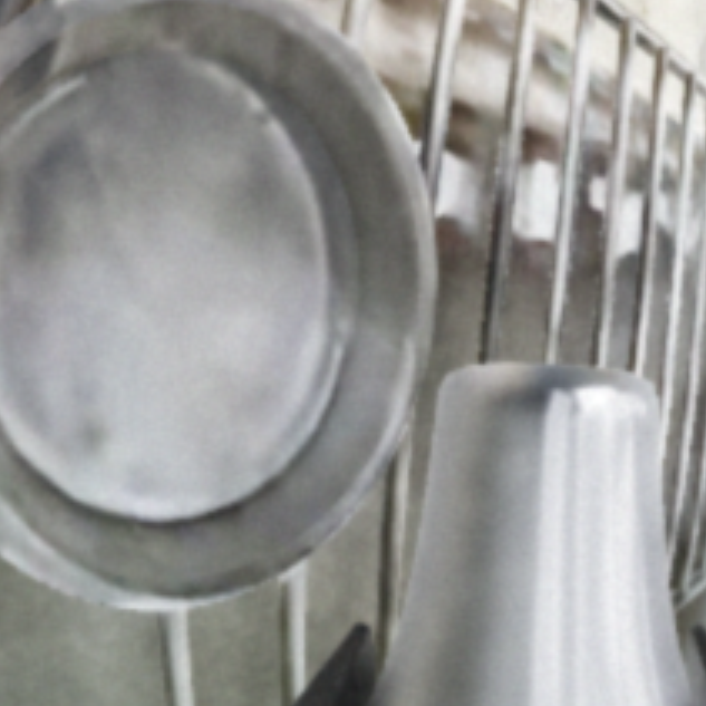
Operator: camera to the spot at (473, 373) distance pls
(in centimetres) Roughly is fine.
Robot: 10 cm
Operator: camera to the round shallow metal dish seen at (179, 403) distance pls
(in centimetres) Roughly is fine.
Robot: 31 cm
Operator: camera to the spot at (138, 286) distance pls
(in centimetres) Roughly is fine.
Robot: 28 cm
